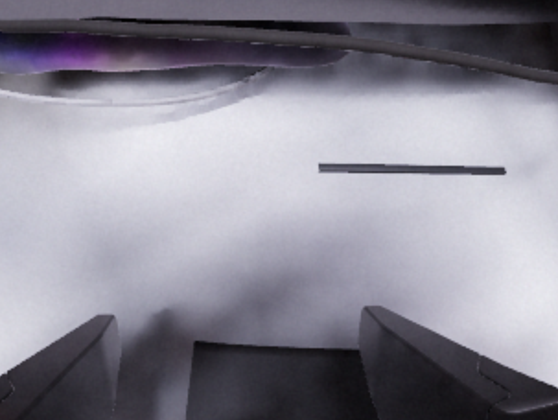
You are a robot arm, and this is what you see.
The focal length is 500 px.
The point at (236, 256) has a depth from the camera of 15.2 cm.
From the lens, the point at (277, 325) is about 14.4 cm away.
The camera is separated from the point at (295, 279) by 15.1 cm.
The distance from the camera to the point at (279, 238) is 15.6 cm.
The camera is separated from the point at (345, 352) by 14.0 cm.
